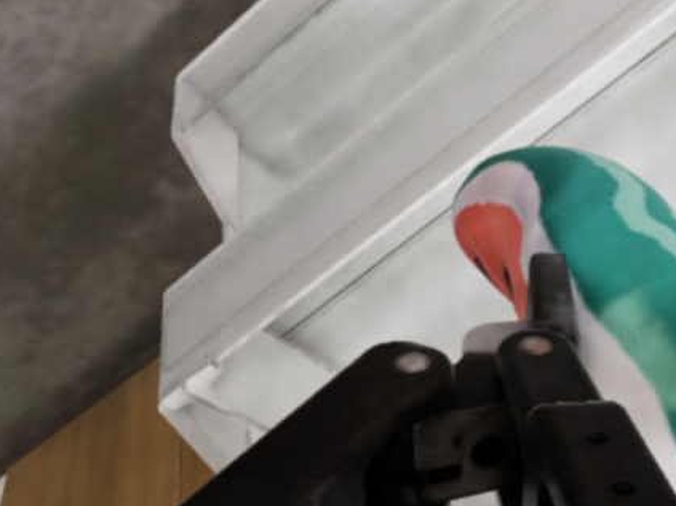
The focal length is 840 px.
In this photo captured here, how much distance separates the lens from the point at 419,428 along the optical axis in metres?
0.118

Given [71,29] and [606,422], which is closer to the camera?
[606,422]

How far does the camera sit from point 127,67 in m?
1.032

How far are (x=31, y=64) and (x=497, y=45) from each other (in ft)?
2.401

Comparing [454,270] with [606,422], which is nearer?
[606,422]

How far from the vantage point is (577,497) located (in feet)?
0.276

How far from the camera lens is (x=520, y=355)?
0.119 metres

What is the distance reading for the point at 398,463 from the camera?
0.123 m

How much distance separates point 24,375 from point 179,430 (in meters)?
0.914

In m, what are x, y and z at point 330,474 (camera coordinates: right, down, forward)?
(0.000, 0.025, 0.098)

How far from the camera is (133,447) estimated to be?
106.7 cm

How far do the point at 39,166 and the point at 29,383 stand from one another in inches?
15.37

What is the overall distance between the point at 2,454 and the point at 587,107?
1.222 meters

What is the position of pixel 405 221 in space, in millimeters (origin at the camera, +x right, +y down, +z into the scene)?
(44, -20, 529)

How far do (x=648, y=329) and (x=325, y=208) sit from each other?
0.329m

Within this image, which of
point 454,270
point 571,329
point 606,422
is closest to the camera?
point 606,422

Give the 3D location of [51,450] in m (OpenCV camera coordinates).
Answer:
(-0.369, 0.261, 1.198)

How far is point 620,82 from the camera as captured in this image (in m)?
0.479

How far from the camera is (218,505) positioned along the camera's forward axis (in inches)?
3.70

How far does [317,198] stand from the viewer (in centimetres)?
48.0

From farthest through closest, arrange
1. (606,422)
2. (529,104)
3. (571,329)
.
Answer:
(529,104)
(571,329)
(606,422)

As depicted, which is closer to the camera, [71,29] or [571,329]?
[571,329]
